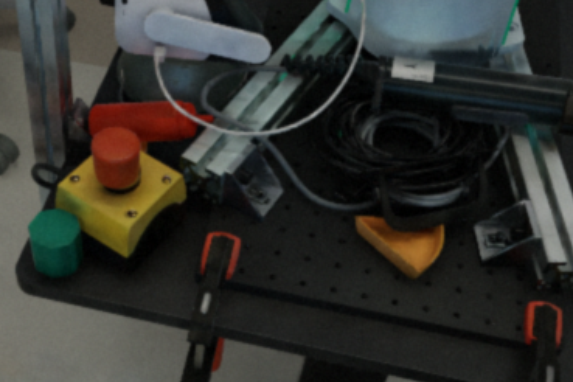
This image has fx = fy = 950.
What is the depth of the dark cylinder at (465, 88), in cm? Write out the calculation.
Real size ≈ 4.5 cm
Edge pixels: (461, 119), (468, 67)
Apparent size = √((468 - 461)² + (119 - 67)²) = 52 px
Distance from the camera = focal length · real size / apparent size = 950 · 4.5 / 52 = 82.2 cm
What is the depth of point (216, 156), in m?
0.79
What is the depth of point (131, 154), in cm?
71.7
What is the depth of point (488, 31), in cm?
85.1
